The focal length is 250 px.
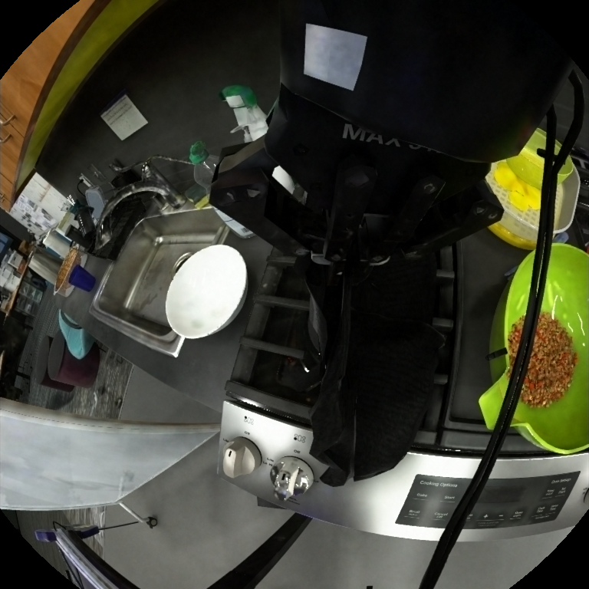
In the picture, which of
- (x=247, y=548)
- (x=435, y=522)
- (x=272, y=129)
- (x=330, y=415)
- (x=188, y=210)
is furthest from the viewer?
(x=247, y=548)

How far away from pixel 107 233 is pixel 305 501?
2.193 ft

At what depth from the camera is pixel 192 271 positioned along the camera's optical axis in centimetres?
46.0

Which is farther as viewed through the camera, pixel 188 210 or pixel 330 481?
pixel 188 210

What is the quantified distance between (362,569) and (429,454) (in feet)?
4.210

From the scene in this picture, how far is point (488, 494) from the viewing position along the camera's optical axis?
0.509 ft

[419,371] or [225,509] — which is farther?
[225,509]

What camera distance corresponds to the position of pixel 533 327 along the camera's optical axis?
0.096m

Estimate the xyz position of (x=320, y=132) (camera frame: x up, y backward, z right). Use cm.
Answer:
(4.5, -6.0, 0.7)

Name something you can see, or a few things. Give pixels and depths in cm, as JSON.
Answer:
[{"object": "black cloth", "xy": [358, 416], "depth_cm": 21.0}, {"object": "faucet spout", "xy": [102, 228], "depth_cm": 47.3}, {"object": "stove knob", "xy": [297, 475], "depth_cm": 23.0}, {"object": "stove grate", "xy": [238, 384], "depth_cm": 28.3}, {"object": "white bowl", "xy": [225, 277], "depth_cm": 46.6}]

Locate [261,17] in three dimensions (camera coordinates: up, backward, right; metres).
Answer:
(0.510, -0.253, -0.060)

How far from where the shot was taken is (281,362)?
0.351 meters

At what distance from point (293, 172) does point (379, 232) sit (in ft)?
0.165

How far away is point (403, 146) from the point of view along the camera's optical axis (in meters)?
0.062

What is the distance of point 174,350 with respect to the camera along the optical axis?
46.3 centimetres

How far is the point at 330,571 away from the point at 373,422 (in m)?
1.375

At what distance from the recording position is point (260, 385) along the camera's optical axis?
322 millimetres

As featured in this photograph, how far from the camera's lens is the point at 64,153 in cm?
66.3
